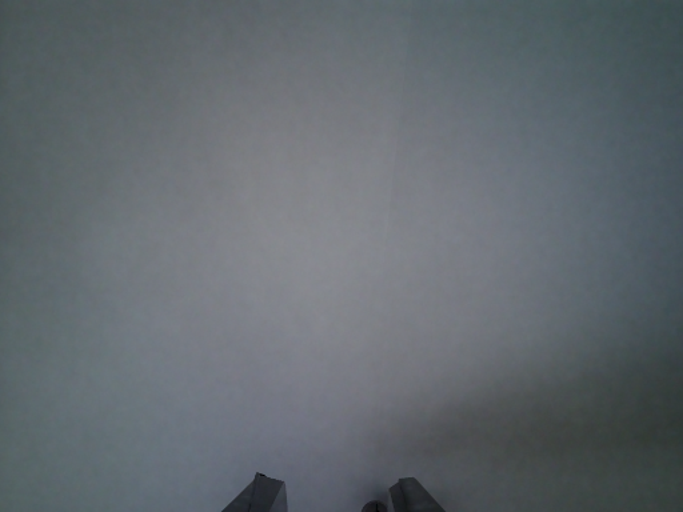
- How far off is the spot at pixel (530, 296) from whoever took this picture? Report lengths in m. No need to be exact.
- 0.10 m
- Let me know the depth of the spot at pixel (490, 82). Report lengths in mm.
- 77 mm
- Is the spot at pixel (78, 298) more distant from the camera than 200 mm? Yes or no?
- No
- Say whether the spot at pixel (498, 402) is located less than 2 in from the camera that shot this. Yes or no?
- No
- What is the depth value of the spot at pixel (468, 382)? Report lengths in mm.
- 106 mm
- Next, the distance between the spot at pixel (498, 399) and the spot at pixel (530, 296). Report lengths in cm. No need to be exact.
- 2 cm
